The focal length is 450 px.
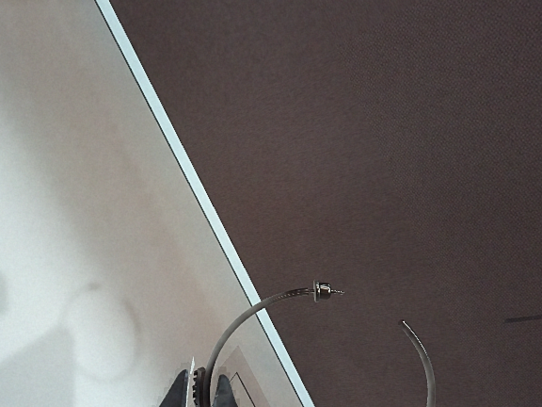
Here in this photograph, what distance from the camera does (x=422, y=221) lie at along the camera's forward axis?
25.9cm

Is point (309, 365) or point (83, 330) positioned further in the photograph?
point (309, 365)

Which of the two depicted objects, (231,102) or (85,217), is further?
(231,102)

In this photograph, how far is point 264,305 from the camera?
3.92 inches

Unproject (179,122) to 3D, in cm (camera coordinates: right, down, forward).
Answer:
(-6.4, -5.7, 30.8)

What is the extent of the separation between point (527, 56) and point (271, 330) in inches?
10.45

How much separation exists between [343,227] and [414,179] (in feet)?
0.18

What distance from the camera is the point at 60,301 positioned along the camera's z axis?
0.24 metres

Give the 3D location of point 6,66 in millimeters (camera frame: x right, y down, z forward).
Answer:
(-150, -78, 244)

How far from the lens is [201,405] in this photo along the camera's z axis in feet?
0.34

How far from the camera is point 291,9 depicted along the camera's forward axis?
0.24 m

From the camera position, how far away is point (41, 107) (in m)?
0.26

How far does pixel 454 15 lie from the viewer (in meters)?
0.21

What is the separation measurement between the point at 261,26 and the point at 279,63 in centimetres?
2.3

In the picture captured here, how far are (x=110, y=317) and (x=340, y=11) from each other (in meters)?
0.21

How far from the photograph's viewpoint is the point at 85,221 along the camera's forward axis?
0.26m

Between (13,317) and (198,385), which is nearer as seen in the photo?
(198,385)
